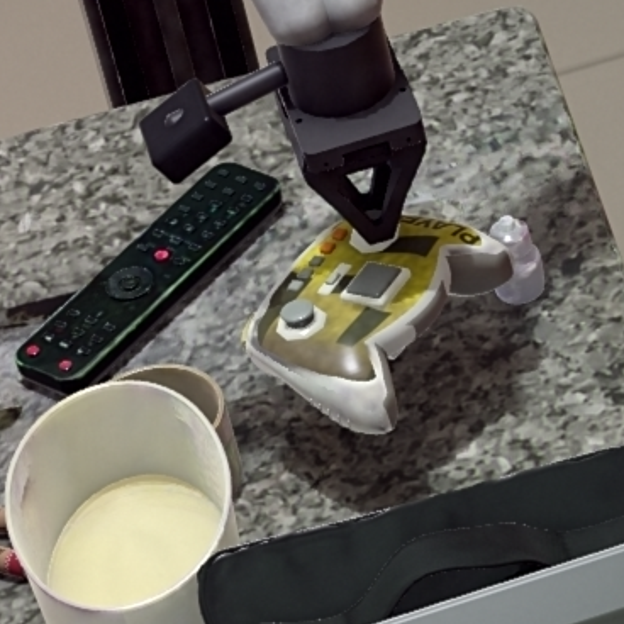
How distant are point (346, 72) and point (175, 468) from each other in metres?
0.232

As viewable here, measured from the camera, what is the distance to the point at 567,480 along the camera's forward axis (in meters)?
2.328

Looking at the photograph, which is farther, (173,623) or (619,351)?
(619,351)

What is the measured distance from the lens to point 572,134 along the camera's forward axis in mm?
2727

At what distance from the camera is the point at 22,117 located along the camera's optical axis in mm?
4049

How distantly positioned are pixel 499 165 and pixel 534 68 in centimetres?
8.9

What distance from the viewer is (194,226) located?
2.702m

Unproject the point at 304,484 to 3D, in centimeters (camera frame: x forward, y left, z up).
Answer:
(254.5, 0.4, -9.4)

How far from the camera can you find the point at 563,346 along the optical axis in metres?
2.589

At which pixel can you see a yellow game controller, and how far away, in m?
(345, 306), 2.507 m

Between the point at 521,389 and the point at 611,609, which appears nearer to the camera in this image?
the point at 611,609

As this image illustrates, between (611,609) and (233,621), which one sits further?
(233,621)

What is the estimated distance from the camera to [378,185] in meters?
2.542

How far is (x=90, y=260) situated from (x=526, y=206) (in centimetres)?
25.7

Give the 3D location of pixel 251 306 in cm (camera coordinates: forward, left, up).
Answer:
(266.6, 3.4, 0.3)

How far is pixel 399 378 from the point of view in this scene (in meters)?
2.595

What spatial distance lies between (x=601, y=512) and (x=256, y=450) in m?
0.317

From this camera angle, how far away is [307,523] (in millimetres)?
2521
